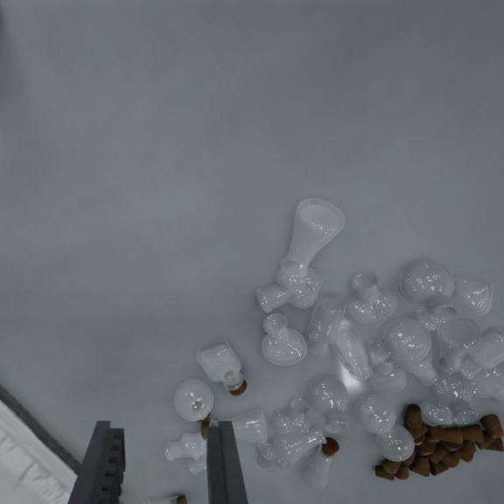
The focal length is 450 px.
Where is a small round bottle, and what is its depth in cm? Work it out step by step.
Pixel: (424, 277)
Edge pixels: (421, 258), (433, 322)
Apparent span = sqrt((433 - 421)**2 + (322 - 258)**2) = 65 px
Physical span ~ 2.3 cm
Distance from the camera = focal length * physical span / apparent span = 450 * 2.3 / 65 = 15.9 cm
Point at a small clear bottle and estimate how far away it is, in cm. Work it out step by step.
Pixel: (295, 443)
Edge pixels: (271, 450), (325, 439)
Apparent span = sqrt((325 - 271)**2 + (450 - 439)**2) = 55 px
Physical span ~ 2.9 cm
Distance from the camera = focal length * physical span / apparent span = 450 * 2.9 / 55 = 23.7 cm
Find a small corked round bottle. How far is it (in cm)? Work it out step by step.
Pixel: (187, 406)
Edge pixels: (193, 379), (193, 420)
Apparent span = 420 - 379 = 41 px
Physical span ~ 1.8 cm
Distance from the camera = focal length * physical span / apparent span = 450 * 1.8 / 41 = 19.8 cm
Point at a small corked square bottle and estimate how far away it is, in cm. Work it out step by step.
Pixel: (215, 359)
Edge pixels: (207, 375), (236, 355)
Apparent span = sqrt((236 - 207)**2 + (375 - 355)**2) = 35 px
Physical span ~ 1.6 cm
Distance from the camera = focal length * physical span / apparent span = 450 * 1.6 / 35 = 20.6 cm
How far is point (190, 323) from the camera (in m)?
0.189
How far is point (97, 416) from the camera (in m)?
0.234
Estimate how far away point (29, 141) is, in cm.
13.6
